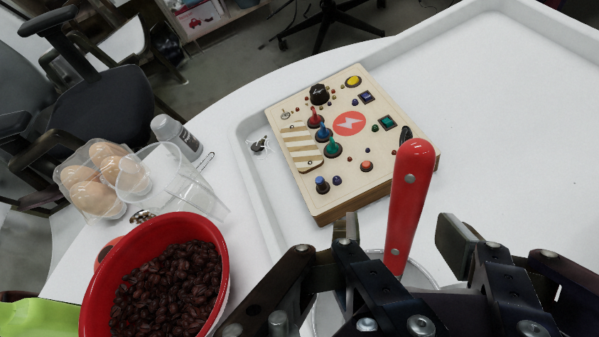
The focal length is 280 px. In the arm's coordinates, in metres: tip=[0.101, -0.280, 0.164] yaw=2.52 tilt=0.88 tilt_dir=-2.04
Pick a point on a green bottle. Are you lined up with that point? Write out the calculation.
Green bottle: pixel (63, 324)
Going straight down, the gripper lands at: (396, 276)
Gap right in the image ≈ -0.325 m
Gap up in the image ≈ -0.056 m
Image right, in the arm's axes = (cos(yaw), sin(yaw)) = (cos(2.52), sin(2.52)) = (-0.813, 0.582)
Image up, in the arm's axes = (-sin(yaw), cos(yaw)) = (-0.582, -0.813)
Move = gap right × image right + gap up × image up = -0.325 × (-0.813, 0.582) + (-0.056) × (-0.582, -0.813) = (0.297, -0.144) m
Goal = tip + move = (0.101, -0.280) + (0.297, -0.144) = (0.398, -0.424) m
Distance to move = √(0.297² + (-0.144)²) = 0.330 m
Lined up (within 0.02 m)? 0.330 ≥ 0.02, so no
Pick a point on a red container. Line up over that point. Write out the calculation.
Red container: pixel (101, 296)
Going straight down, the gripper lands at: (396, 276)
Gap right in the image ≈ -0.303 m
Gap up in the image ≈ -0.027 m
Image right, in the arm's axes = (cos(yaw), sin(yaw)) = (cos(2.52), sin(2.52)) = (-0.813, 0.582)
Image up, in the arm's axes = (-sin(yaw), cos(yaw)) = (-0.582, -0.813)
Move = gap right × image right + gap up × image up = -0.303 × (-0.813, 0.582) + (-0.027) × (-0.582, -0.813) = (0.262, -0.154) m
Goal = tip + move = (0.101, -0.280) + (0.262, -0.154) = (0.363, -0.434) m
Distance to move = √(0.262² + (-0.154)²) = 0.304 m
Lined up before moving (within 0.02 m)? 0.304 ≥ 0.02, so no
